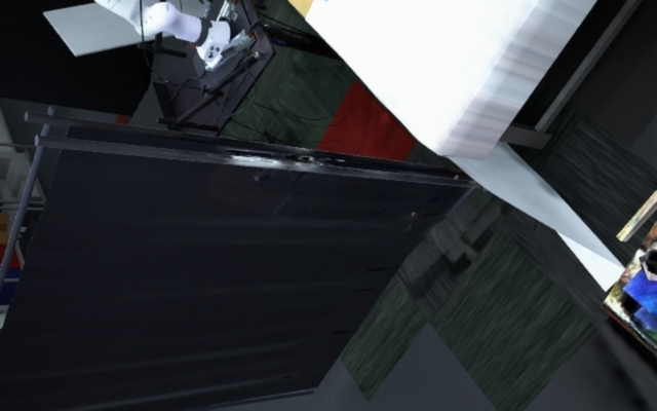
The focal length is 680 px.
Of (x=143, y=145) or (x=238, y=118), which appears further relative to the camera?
(x=238, y=118)

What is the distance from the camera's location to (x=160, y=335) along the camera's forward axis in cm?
270.1

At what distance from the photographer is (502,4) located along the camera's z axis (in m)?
2.23

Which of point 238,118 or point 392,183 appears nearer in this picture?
point 392,183

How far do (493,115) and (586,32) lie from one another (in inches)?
28.24

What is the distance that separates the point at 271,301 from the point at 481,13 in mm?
1458

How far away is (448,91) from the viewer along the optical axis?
7.796 ft

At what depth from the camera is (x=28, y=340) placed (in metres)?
2.36

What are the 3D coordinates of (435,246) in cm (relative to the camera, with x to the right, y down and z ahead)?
(51.9, 19.6, 331.3)

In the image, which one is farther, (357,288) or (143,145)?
(357,288)

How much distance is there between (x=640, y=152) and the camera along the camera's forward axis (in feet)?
8.52

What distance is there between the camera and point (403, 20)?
8.368ft

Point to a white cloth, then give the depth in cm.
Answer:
(491, 75), 225.6 cm

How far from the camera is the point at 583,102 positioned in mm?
2778

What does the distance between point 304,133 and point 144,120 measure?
95.2 cm

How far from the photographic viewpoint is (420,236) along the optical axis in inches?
125.31

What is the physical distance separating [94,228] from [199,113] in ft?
4.38

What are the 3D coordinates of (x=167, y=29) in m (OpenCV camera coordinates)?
(-0.681, -0.747, 2.902)
